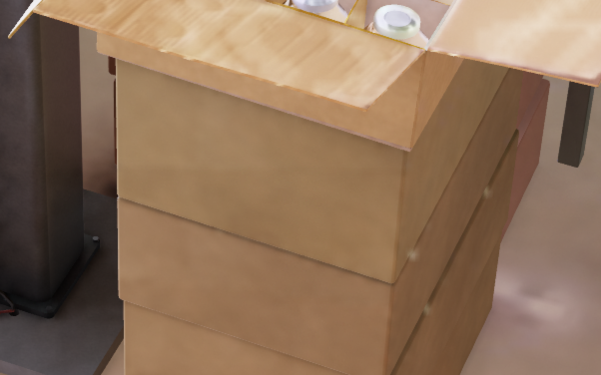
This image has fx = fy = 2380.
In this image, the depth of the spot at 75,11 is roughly 9.2 feet.
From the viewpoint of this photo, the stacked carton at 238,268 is 10.8 feet away.
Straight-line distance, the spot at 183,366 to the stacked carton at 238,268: 0.8 feet.
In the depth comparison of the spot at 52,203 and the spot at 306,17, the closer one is the spot at 306,17.
